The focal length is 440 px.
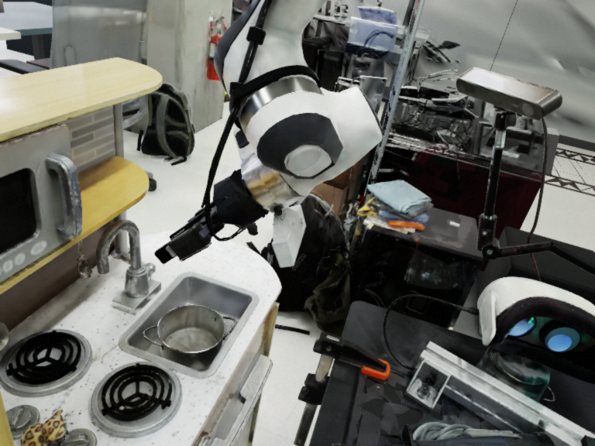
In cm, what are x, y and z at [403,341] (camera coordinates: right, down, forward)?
(16.8, 18.7, 70.1)

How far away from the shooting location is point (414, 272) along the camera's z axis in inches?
64.74

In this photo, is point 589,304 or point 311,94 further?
point 589,304

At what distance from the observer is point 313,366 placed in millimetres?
1550

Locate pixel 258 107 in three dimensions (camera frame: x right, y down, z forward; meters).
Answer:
(-0.039, -0.117, 0.445)

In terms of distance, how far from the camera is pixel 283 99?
43.7 centimetres

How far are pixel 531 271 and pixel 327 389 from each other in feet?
4.402

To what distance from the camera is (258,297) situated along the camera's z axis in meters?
0.942

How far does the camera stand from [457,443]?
1.592 ft

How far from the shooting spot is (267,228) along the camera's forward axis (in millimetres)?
2312

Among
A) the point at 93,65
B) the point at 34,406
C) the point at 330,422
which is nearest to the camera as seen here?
the point at 330,422

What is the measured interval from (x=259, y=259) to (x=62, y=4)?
133.9cm

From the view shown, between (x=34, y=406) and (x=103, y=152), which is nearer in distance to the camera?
(x=34, y=406)

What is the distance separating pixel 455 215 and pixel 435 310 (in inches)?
15.37

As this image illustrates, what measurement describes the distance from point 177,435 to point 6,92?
52.5 centimetres

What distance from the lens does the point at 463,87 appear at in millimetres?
686

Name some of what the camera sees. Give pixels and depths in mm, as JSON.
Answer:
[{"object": "white vr headset", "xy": [558, 319], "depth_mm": 577}, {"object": "faucet", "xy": [134, 235], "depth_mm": 801}, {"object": "backpack", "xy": [336, 303], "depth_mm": 1644}, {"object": "folded cloths", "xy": [397, 214], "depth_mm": 1574}, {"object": "leopard print plush", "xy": [36, 437], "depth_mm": 579}]

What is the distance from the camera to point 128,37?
6.490 ft
